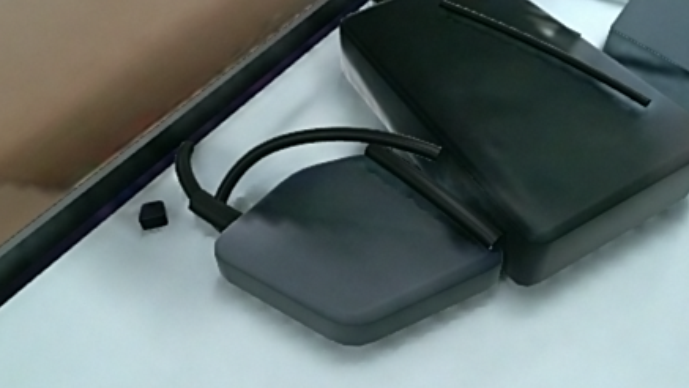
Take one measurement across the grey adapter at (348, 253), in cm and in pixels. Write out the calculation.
True size ≈ 8.1 cm
Opposite edges: (263, 195), (436, 313)
Size in pixels = √((436 − 263)² + (313 − 195)²) = 209 px
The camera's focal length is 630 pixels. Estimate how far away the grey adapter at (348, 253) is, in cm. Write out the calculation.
Depth = focal length × true size / size in pixels = 630 × 8.1 / 209 = 24.4 cm
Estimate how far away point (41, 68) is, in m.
0.339
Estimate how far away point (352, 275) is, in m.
0.228
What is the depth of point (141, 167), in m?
0.301
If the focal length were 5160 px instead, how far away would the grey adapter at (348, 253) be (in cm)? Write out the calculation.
Depth = focal length × true size / size in pixels = 5160 × 8.1 / 209 = 200.0 cm
